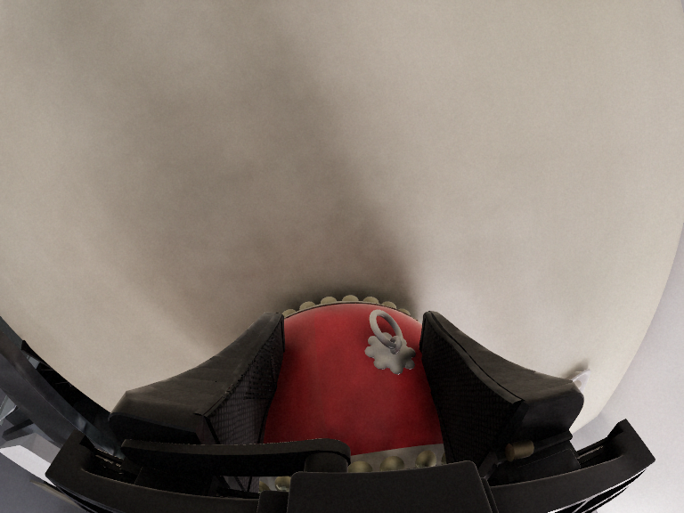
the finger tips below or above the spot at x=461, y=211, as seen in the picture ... Below
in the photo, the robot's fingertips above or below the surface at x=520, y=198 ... Below
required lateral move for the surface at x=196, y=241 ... Left
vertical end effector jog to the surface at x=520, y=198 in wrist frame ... 5.2 cm up
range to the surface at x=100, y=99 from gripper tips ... 16.2 cm
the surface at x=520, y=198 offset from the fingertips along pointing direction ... 5.2 cm
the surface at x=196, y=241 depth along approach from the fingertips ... 3.3 cm
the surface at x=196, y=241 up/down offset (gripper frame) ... 3.1 cm up
